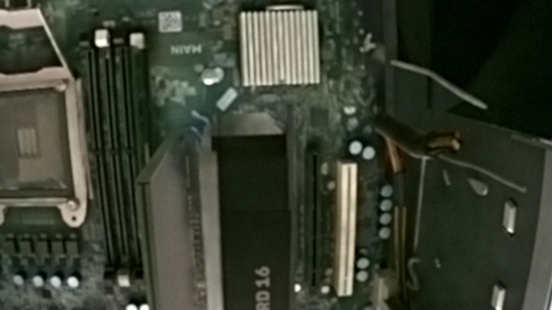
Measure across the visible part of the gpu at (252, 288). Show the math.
Actual size ~ 1.1 cm
Endpoints: (206, 288), (295, 288)
Size in the image = 295 - 206 = 89 px
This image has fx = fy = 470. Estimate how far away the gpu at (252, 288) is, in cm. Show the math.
Distance = focal length * actual size / size in the image = 470 * 1.1 / 89 = 5.8 cm
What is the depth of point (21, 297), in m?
0.294
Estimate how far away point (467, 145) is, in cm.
19.9
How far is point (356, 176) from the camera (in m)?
0.280
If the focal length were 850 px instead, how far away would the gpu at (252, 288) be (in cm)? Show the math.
Distance = focal length * actual size / size in the image = 850 * 1.1 / 89 = 10.5 cm
